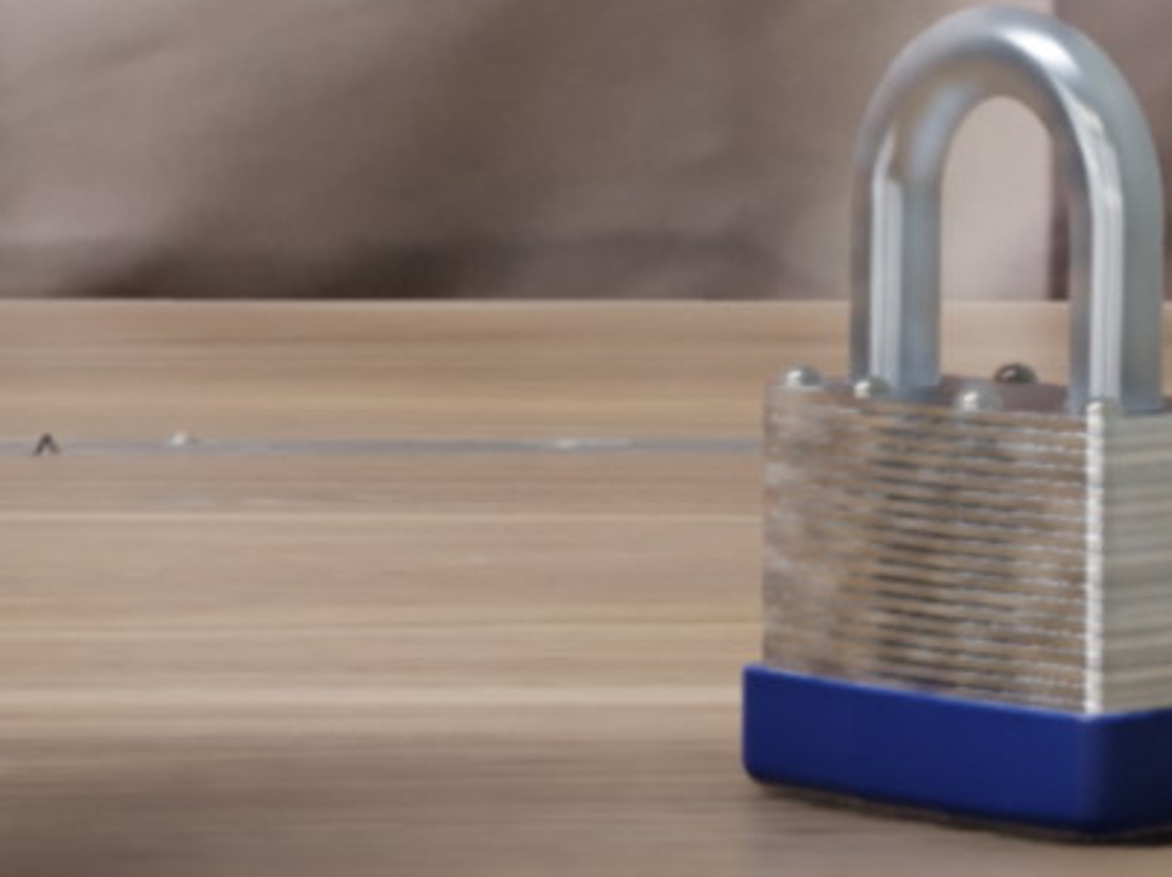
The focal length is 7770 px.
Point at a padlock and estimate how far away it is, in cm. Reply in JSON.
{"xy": [1071, 615], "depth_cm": 71.9}
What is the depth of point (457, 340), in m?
1.248
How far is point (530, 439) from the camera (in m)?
1.090
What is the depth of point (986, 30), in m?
0.735
